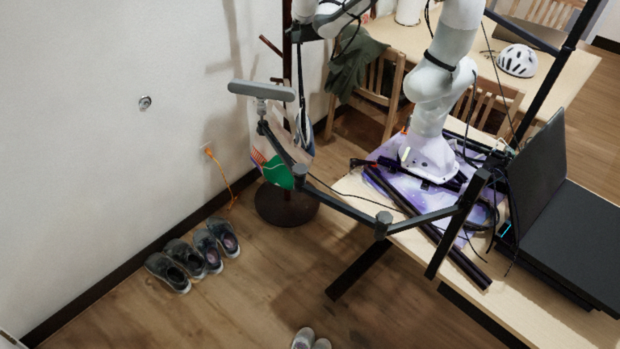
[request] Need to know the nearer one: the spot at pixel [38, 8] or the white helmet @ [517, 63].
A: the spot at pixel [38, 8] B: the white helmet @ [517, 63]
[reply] A: the spot at pixel [38, 8]
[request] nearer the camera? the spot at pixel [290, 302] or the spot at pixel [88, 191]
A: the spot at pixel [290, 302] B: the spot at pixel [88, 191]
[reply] B: the spot at pixel [88, 191]
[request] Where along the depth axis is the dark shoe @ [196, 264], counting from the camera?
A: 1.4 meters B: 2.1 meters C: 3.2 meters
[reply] B: 2.1 meters
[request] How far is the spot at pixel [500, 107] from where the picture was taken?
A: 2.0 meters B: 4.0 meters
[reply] A: 2.0 meters
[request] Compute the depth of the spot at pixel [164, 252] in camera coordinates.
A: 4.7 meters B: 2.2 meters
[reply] B: 2.2 meters
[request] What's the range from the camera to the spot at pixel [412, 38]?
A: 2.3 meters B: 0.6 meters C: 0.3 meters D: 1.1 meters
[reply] A: 2.3 meters
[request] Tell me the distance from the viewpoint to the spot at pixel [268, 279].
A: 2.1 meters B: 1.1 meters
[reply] A: 2.1 meters
